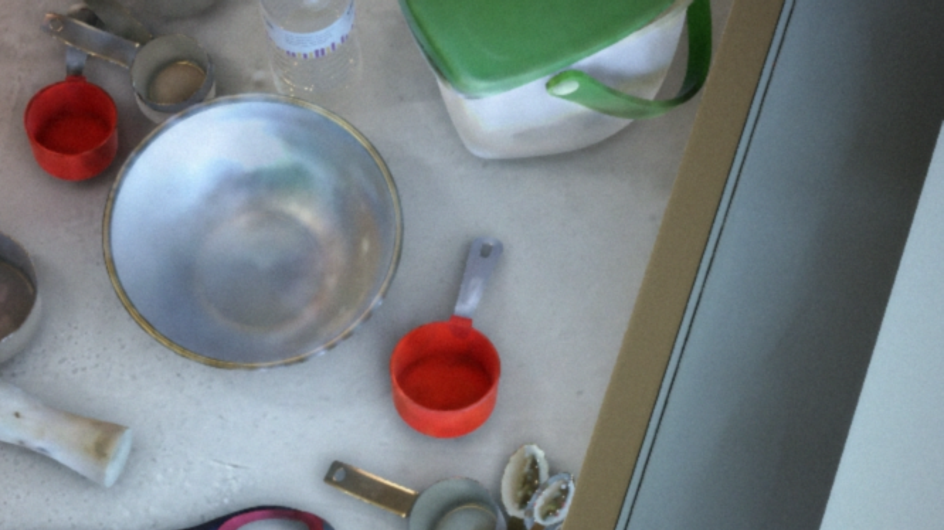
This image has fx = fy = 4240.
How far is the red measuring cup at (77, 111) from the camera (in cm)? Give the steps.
Real size ≈ 6.3 cm
Edges: (28, 138), (108, 94)
Size in pixels = √((108 − 28)² + (138 − 94)²) = 91 px
Depth = focal length × real size / size in pixels = 4240 × 6.3 / 91 = 293.5 cm
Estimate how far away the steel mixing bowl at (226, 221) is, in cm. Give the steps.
Real size ≈ 19.8 cm
Edges: (102, 231), (403, 231)
Size in pixels = 403 − 102 = 301 px
Depth = focal length × real size / size in pixels = 4240 × 19.8 / 301 = 278.9 cm
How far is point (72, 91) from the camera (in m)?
2.87
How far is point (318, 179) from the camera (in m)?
2.85
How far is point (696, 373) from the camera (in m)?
1.62
